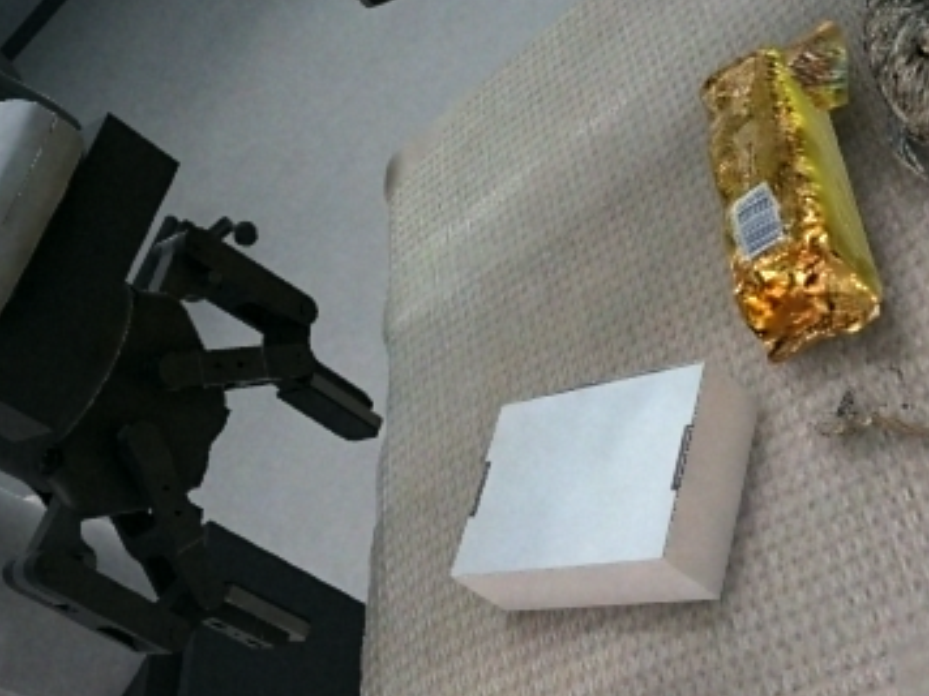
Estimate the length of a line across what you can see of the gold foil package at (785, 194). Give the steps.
Real span ≈ 5.7 cm
Edge pixels: (723, 204), (850, 184)
Span in pixels = √((850 - 723)² + (204 - 184)²) = 129 px
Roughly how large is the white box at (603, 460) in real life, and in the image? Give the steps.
Real span ≈ 10.3 cm
Edge pixels: (599, 380), (612, 604)
Span in pixels = √((612 - 599)² + (604 - 380)²) = 224 px
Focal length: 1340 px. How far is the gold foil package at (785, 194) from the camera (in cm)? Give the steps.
Depth = focal length × real span / span in pixels = 1340 × 5.7 / 129 = 59.2 cm
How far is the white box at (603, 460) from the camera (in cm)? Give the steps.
Depth = focal length × real span / span in pixels = 1340 × 10.3 / 224 = 61.6 cm
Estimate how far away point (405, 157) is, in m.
0.982
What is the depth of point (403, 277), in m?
0.892
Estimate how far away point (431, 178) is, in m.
0.935
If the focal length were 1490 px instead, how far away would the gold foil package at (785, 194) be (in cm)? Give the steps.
Depth = focal length × real span / span in pixels = 1490 × 5.7 / 129 = 65.8 cm
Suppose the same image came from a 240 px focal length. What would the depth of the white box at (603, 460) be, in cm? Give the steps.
Depth = focal length × real span / span in pixels = 240 × 10.3 / 224 = 11.0 cm
